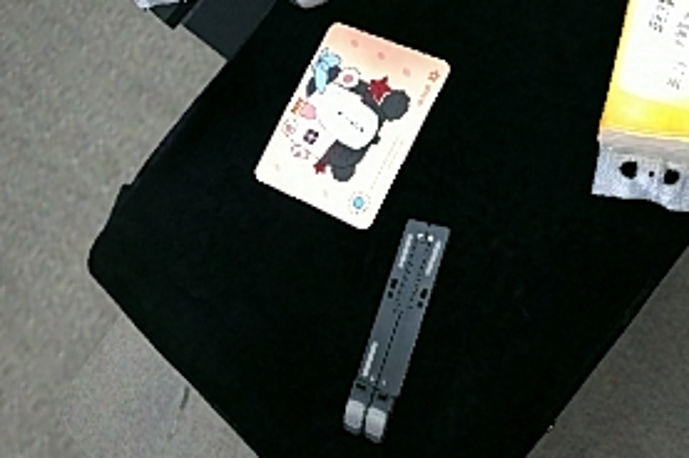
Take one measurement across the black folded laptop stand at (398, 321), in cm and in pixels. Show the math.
Real size ≈ 27.9 cm
Edges: (362, 432), (431, 224)
Size in the image = √((431 - 362)² + (432 - 224)²) = 219 px
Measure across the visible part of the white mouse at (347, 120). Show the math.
Real size ≈ 9.7 cm
Edges: (316, 104), (375, 134)
Size in the image = √((375 - 316)² + (134 - 104)²) = 66 px
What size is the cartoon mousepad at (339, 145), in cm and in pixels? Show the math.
Real size ≈ 25.8 cm
Edges: (311, 203), (391, 42)
Size in the image = √((391 - 311)² + (203 - 42)²) = 180 px
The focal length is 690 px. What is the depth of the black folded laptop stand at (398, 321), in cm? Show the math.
Distance = focal length × real size / size in the image = 690 × 27.9 / 219 = 87.9 cm
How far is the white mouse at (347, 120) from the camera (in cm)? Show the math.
Distance = focal length × real size / size in the image = 690 × 9.7 / 66 = 101.4 cm
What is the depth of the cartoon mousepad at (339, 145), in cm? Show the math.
Distance = focal length × real size / size in the image = 690 × 25.8 / 180 = 98.9 cm
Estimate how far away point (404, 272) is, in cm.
89.9
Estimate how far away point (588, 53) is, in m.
0.905
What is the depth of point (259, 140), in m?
1.029
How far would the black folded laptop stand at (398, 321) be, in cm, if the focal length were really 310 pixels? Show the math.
Distance = focal length × real size / size in the image = 310 × 27.9 / 219 = 39.5 cm
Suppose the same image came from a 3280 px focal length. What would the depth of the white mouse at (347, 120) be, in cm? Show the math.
Distance = focal length × real size / size in the image = 3280 × 9.7 / 66 = 482.1 cm
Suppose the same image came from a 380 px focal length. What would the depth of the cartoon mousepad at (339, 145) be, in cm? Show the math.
Distance = focal length × real size / size in the image = 380 × 25.8 / 180 = 54.5 cm
